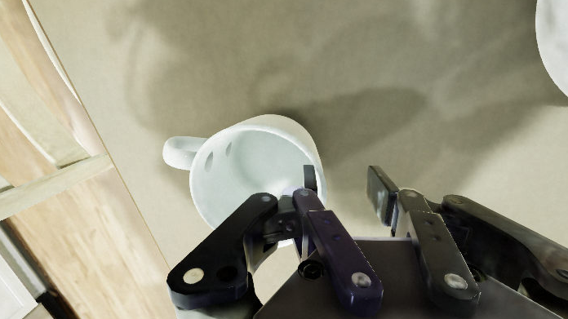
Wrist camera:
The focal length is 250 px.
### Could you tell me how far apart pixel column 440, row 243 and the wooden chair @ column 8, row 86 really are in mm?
531

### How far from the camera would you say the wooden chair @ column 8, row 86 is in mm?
361

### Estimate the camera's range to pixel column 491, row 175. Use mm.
213

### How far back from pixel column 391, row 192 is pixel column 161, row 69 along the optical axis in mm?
89

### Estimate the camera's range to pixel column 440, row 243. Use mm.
82

